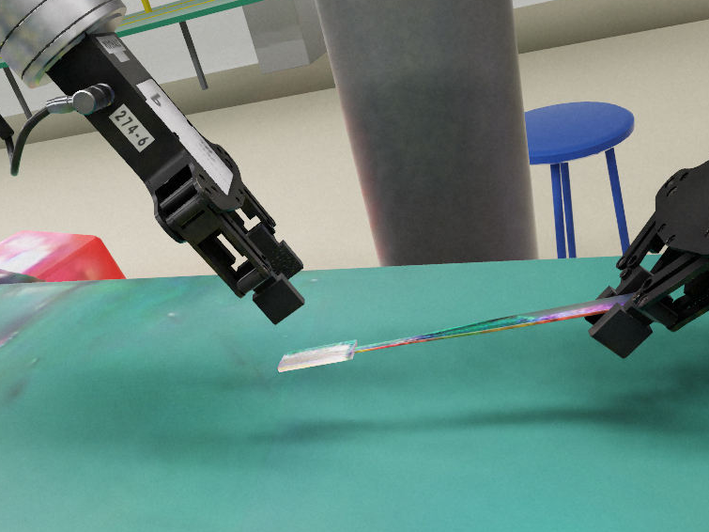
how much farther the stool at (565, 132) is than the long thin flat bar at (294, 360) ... 962 mm.
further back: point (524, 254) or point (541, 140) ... Point (541, 140).
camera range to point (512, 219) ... 640 mm.
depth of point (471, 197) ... 611 mm.
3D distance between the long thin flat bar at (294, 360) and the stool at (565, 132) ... 1098 mm.
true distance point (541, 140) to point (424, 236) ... 753 mm.
